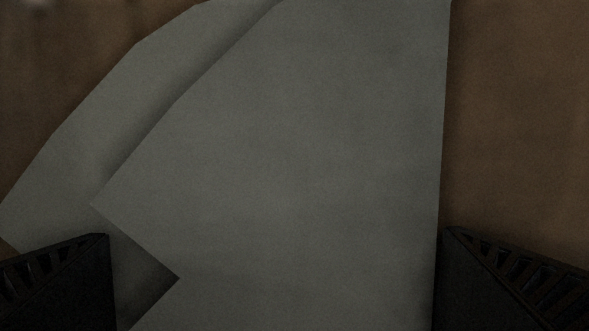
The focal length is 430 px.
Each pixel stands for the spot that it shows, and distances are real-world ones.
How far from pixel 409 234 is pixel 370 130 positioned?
0.019 m

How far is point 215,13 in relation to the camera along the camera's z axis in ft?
0.224

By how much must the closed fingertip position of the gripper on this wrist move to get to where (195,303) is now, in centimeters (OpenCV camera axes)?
(-1.3, 0.1, -1.1)

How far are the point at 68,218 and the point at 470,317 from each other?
0.224 ft

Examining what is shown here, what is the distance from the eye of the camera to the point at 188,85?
7.1 cm

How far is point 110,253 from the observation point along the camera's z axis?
77 millimetres

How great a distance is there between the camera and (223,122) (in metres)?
0.068

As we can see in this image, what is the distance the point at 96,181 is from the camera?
0.244 ft

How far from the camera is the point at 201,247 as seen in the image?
72 mm

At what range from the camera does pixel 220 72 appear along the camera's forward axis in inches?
2.62

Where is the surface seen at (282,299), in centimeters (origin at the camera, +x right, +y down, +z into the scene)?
(-0.2, 2.3, 7.5)

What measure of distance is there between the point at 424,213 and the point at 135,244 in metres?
0.051

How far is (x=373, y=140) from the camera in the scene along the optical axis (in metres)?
0.071

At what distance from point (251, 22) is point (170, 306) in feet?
0.162

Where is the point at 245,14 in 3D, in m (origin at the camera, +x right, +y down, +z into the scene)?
(-0.008, -0.024, 0.068)

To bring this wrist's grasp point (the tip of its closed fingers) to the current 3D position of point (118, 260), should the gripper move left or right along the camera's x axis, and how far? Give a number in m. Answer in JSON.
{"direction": "left", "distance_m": 0.028}

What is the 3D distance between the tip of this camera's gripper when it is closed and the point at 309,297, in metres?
0.011

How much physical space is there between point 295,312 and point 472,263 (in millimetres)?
31

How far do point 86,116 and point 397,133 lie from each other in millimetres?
52

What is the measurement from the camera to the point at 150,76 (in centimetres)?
7.0

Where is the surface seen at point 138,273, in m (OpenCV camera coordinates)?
(-0.028, 0.019, 0.078)
